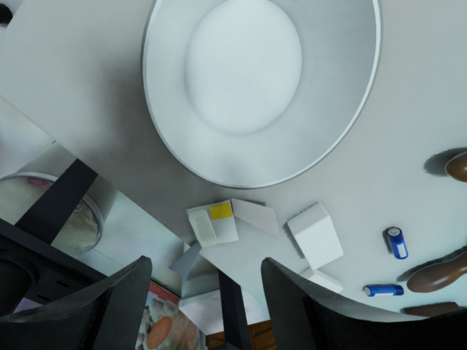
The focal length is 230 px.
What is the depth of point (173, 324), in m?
1.036
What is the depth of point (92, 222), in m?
0.572
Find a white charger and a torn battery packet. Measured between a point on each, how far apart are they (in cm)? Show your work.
White charger: pixel (315, 235), depth ≈ 23.4 cm
Torn battery packet: pixel (217, 220), depth ≈ 24.1 cm
Offset across the image ≈ 10.0 cm
Depth offset = 24.1 − 23.4 = 0.7 cm
Distance = √(offset across the image² + depth offset²) = √(10.0² + 0.7²) = 10.0 cm
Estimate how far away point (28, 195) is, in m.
0.516
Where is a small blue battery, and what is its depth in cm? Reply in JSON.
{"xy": [399, 240], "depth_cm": 26.0}
